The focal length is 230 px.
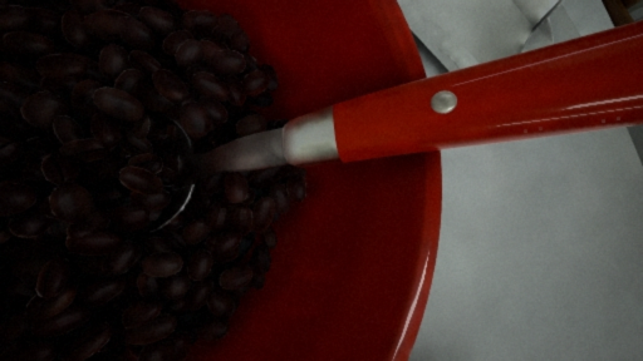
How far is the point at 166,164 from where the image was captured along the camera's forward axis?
2.83 inches

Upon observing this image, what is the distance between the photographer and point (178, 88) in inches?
2.64

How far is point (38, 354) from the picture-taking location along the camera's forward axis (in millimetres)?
51

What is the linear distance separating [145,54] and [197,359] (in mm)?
91

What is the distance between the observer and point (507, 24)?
0.402 feet

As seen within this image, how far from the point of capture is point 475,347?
114 mm

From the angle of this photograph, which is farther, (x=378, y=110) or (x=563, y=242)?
(x=563, y=242)

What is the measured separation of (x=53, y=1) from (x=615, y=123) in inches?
5.29

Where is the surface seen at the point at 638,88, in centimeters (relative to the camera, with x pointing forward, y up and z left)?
(3.1, 1.3, -4.4)

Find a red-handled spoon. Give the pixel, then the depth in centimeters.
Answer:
(541, 85), 3.5 centimeters

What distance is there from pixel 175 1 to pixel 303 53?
4.4 cm

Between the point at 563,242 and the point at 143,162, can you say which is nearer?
the point at 143,162

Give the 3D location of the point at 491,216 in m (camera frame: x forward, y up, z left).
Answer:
(0.125, -0.020, -0.094)

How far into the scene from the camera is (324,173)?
79 millimetres

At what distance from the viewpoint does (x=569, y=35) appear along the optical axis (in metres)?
0.155

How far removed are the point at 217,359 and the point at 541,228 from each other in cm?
17.5

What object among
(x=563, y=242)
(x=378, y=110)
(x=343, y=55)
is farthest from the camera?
(x=563, y=242)

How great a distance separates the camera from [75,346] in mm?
54
